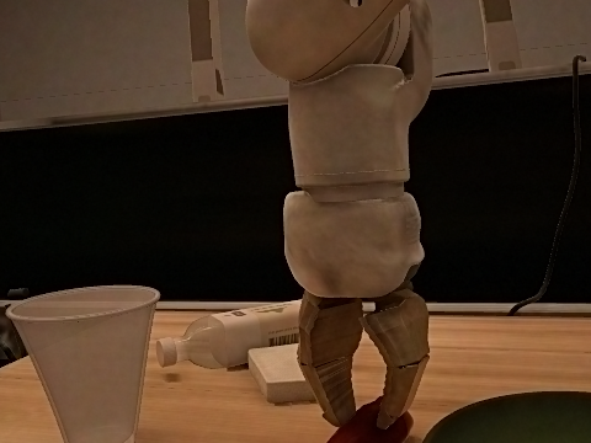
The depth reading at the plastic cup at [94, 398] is 41.7 cm.
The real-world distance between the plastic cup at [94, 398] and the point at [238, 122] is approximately 83.6 cm.
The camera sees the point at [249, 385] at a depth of 57.5 cm.
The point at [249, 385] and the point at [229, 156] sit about 69.5 cm from each other.
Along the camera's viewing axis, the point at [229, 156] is 119.5 cm out.
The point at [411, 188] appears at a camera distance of 110.6 cm.
